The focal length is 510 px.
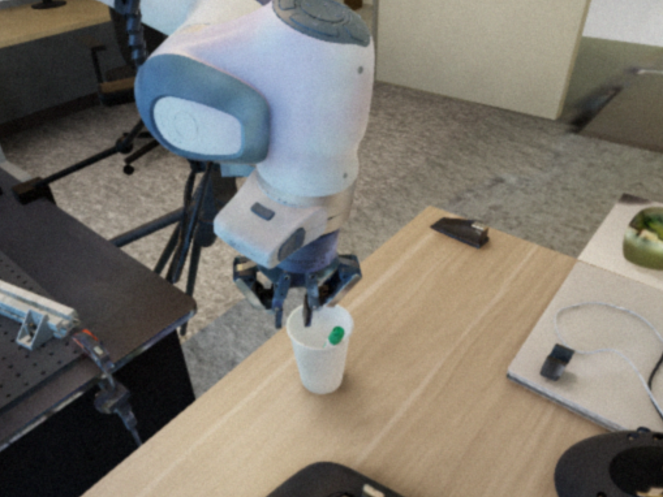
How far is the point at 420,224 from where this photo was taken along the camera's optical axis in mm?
1048

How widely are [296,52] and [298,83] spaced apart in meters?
0.020

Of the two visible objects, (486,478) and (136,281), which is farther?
(136,281)

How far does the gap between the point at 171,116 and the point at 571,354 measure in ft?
1.957

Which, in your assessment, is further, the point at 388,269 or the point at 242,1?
the point at 388,269

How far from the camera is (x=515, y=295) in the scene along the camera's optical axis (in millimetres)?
876

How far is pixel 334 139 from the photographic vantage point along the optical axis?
373mm

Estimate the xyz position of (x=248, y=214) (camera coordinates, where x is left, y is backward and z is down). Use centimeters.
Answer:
(6.8, -41.4, -2.8)

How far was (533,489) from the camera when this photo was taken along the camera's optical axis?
0.613 m

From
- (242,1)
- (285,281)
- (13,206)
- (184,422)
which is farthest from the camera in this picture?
(13,206)

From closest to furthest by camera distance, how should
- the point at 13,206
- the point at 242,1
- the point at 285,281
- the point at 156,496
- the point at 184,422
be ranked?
the point at 242,1 < the point at 285,281 < the point at 156,496 < the point at 184,422 < the point at 13,206

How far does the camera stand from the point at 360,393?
72.0 cm

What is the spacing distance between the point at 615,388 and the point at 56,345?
0.801 m

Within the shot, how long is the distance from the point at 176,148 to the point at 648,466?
1.801ft

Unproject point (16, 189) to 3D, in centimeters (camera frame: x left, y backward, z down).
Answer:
(71.5, -112.2, -13.5)

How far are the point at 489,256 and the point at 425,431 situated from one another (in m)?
0.400

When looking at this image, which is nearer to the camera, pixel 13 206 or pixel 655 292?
pixel 655 292

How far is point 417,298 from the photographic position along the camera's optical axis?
0.873m

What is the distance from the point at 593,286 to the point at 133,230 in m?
0.841

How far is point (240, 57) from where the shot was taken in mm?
347

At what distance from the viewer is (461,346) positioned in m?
0.788

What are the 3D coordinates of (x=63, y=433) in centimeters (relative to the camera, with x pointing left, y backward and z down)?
(41.5, -77.4, 28.7)

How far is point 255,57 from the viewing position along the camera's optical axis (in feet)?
1.128
